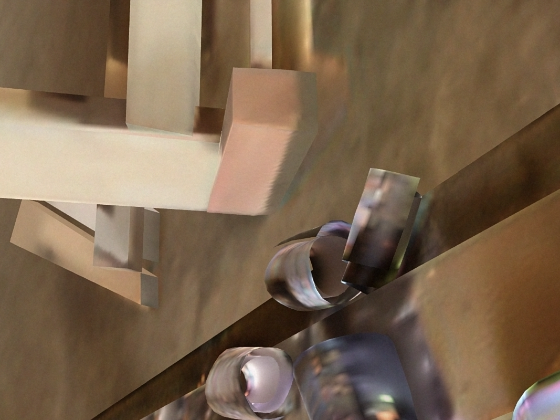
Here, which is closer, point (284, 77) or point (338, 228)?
point (338, 228)

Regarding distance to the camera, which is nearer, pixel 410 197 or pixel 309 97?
pixel 410 197

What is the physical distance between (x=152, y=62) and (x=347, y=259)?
1355 millimetres

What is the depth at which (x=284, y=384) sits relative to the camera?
0.45 meters

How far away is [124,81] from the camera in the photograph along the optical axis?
7.303 feet

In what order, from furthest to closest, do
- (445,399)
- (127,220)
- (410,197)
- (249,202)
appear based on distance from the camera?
(127,220), (249,202), (410,197), (445,399)

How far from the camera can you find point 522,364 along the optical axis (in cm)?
37.3

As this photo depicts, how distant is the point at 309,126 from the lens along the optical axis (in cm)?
170.3

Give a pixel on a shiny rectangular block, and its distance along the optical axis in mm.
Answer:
(381, 203), 431 mm

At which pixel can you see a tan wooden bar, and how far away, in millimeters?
(143, 286), 2090 millimeters

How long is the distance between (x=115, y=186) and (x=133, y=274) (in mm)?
314

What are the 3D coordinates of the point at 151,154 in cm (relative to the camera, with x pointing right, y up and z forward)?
(-13.1, 5.7, 176.7)

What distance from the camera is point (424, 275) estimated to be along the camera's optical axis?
1.347 feet

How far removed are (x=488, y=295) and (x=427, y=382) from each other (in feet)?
0.09

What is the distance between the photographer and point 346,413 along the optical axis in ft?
1.27

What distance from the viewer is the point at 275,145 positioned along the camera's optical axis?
1.71m

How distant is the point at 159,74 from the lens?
1768mm

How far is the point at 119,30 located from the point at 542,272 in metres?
1.94

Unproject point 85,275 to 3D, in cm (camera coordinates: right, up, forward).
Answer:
(-25.1, -8.4, 223.3)
